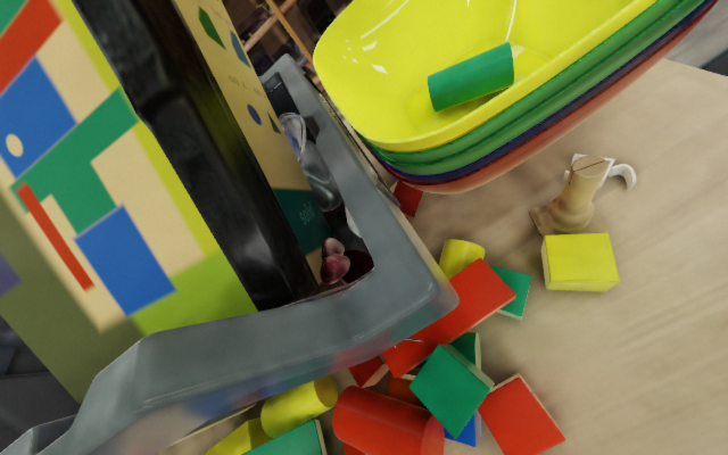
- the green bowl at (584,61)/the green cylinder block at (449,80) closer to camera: The green bowl.
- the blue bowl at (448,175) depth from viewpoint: 13.6 cm.
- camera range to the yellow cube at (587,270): 14.0 cm.
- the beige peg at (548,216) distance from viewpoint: 17.0 cm.
